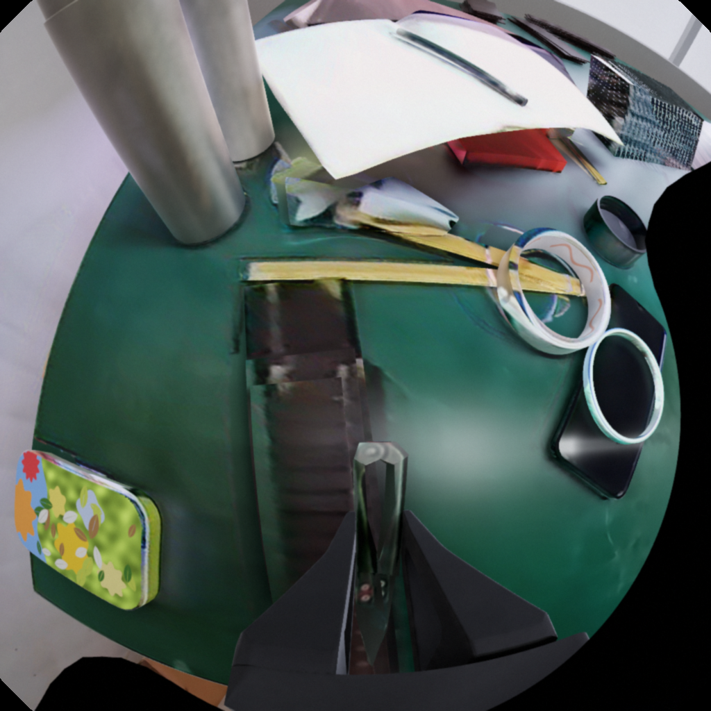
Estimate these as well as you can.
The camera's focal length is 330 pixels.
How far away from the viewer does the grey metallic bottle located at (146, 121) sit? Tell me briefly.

Depth: 118 mm.

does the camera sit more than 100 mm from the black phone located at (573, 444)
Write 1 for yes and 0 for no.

1

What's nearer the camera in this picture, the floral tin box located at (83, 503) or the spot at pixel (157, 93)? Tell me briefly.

The spot at pixel (157, 93), by the look of it.

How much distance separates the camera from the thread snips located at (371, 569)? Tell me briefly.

About 109 mm from the camera.

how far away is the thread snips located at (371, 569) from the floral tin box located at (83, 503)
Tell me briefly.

approx 179 mm

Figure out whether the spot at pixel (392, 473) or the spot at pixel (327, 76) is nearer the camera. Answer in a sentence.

The spot at pixel (392, 473) is closer to the camera.

